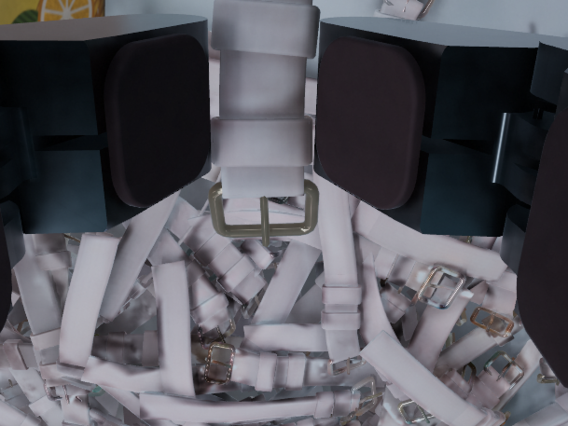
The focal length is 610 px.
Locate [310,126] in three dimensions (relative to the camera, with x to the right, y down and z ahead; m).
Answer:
(0.006, -0.020, 0.141)

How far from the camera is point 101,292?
13.73 inches

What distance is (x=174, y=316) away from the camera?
374 millimetres

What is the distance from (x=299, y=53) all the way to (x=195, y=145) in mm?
32

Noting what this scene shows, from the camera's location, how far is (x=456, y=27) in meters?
0.123

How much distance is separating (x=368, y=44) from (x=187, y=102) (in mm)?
37

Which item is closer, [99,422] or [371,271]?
[371,271]

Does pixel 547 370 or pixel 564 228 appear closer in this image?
pixel 564 228

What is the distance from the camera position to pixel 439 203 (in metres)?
0.108

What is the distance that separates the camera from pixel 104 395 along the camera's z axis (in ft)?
1.587

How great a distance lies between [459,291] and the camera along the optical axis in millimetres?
371

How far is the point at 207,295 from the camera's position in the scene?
383 mm

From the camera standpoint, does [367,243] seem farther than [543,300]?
Yes

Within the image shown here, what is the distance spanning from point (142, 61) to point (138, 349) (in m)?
0.328

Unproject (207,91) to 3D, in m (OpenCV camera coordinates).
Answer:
(-0.016, -0.025, 0.128)

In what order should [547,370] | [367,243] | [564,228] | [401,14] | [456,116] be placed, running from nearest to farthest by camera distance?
[564,228] < [456,116] < [401,14] < [367,243] < [547,370]

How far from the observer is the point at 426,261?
36.8cm

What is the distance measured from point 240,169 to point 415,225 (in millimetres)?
49

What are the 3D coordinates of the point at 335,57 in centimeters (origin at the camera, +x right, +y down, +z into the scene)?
(1.0, -3.0, 12.1)

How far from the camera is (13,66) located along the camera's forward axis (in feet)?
0.315

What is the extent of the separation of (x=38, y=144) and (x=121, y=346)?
32.3cm

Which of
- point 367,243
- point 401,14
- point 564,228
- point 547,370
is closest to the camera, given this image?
point 564,228

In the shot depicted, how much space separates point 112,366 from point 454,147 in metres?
0.320
